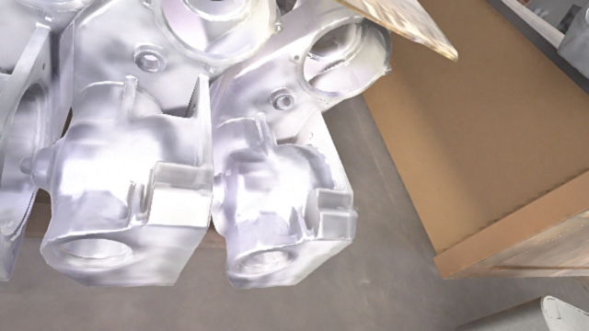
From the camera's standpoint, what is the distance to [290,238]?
0.365m

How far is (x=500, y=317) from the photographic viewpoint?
0.593 metres

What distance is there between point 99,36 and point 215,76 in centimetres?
12.5

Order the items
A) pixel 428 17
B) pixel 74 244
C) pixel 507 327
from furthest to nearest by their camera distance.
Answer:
pixel 507 327 → pixel 428 17 → pixel 74 244

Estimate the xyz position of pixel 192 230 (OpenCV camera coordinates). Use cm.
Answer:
(-9.4, 6.0, 30.0)

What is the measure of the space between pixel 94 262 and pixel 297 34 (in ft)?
1.084

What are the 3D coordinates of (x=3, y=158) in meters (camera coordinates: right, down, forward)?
(-0.226, -0.005, 0.253)

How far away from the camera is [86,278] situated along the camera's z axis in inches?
13.55

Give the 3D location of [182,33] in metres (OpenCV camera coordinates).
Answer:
(-0.147, -0.173, 0.427)

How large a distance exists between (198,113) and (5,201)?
232 millimetres

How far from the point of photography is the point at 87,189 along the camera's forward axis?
0.985 feet

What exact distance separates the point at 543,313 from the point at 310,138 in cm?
47.7

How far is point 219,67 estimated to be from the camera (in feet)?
1.281

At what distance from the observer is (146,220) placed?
282mm

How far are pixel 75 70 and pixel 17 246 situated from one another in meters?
0.199

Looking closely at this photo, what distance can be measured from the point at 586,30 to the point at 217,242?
0.747 meters

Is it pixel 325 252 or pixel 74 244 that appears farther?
pixel 325 252

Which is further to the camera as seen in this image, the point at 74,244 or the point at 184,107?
the point at 184,107

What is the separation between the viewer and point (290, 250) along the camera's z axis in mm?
370

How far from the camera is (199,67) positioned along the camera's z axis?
0.388 metres

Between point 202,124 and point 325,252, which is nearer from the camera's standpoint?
point 202,124

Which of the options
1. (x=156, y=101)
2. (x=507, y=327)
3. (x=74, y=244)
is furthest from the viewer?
(x=507, y=327)

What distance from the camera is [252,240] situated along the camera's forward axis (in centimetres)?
35.8
